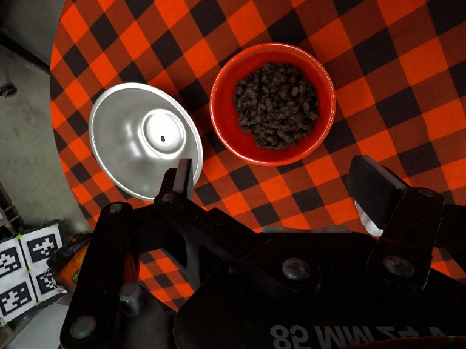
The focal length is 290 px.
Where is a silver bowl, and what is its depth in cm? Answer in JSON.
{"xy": [126, 113], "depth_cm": 48.7}
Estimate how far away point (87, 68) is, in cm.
49.6
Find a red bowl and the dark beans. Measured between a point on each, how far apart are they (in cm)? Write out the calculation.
Red bowl: pixel (254, 56), depth ≈ 36.6 cm
Dark beans: pixel (254, 86), depth ≈ 39.3 cm
Gap in the image plane ≈ 3.1 cm
Depth gap = 39.3 - 36.6 = 2.7 cm
Straight-line distance = √(gap in the image plane² + depth gap²) = √(3.1² + 2.7²) = 4.1 cm
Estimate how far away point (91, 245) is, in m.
0.09
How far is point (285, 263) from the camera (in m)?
0.07
